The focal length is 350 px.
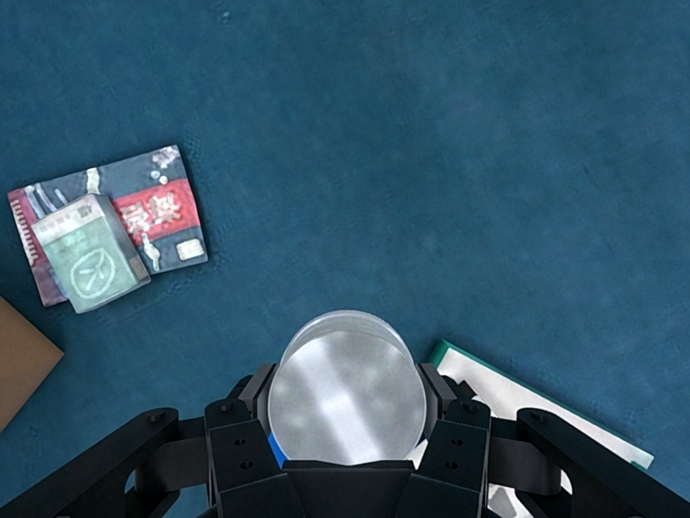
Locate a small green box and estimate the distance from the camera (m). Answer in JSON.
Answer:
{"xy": [111, 270], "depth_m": 0.267}

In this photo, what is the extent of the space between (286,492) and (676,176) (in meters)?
0.387

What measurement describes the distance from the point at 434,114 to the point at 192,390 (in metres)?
0.313

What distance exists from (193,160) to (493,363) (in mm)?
309

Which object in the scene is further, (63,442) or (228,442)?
(63,442)

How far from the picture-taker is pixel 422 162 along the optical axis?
0.967ft

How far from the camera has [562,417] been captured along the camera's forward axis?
0.279 metres

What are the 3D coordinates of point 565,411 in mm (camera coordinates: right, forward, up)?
(174, 279, -120)

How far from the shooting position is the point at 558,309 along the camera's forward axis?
0.302 meters

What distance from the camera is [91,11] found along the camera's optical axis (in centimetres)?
28.8

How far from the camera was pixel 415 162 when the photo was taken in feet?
0.967

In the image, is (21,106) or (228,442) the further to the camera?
(21,106)

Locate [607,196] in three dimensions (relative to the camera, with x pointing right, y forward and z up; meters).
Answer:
(0.221, 0.296, 0.052)

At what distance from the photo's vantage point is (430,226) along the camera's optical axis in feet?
0.977

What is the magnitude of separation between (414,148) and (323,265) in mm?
124

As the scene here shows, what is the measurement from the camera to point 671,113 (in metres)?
0.292

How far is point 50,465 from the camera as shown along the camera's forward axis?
310mm
